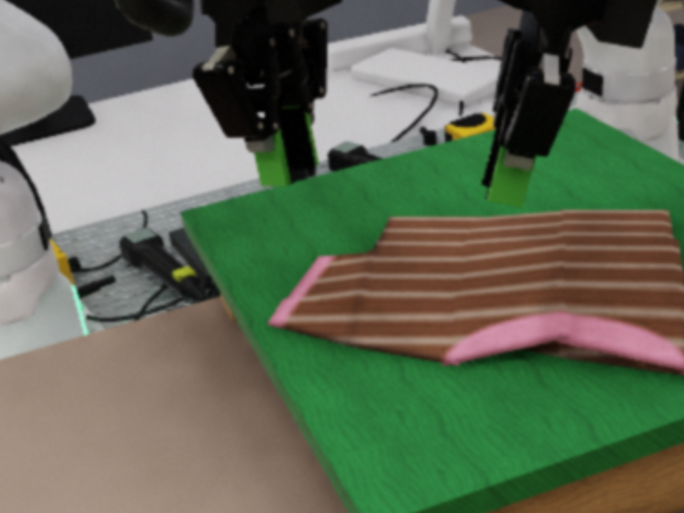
Query: The spot at (467,175) is less than 40 cm from camera, true?
Result: no
Query: How far away does the spot at (662,392) sit from the point where this was shot?
Result: around 66.9 cm
Query: What's the 3D distance the spot at (662,392) to the spot at (467,175)?
Result: around 36.4 cm
Query: Please verify whether the lens is less than 30 cm from the spot at (258,63).
Result: no
Query: Depth estimate for the spot at (635,184), please.
Result: around 92.8 cm
Query: Compared with the spot at (164,192), is the spot at (341,67) closer to the camera?
Result: no
Query: At what distance from the camera does the spot at (556,89) appear?
Result: around 59.6 cm
